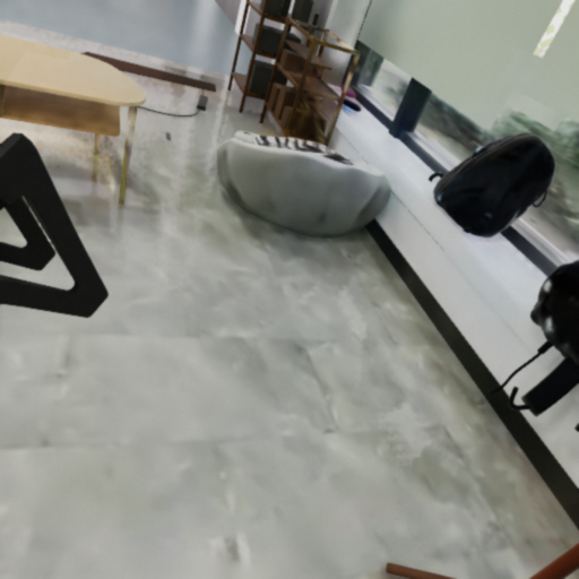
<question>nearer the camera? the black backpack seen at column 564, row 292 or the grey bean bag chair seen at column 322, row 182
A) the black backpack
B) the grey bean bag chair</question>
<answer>A</answer>
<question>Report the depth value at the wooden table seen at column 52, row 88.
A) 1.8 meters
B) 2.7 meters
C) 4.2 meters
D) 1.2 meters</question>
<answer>A</answer>
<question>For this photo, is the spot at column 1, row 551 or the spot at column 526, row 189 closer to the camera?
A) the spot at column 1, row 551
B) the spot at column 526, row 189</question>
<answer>A</answer>
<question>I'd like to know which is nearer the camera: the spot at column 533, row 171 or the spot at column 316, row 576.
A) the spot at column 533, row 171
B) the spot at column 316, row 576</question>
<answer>B</answer>
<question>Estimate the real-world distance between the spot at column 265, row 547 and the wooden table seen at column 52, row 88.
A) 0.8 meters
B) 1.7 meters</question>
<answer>B</answer>
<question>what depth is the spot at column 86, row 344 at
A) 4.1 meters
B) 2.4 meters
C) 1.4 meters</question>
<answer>C</answer>
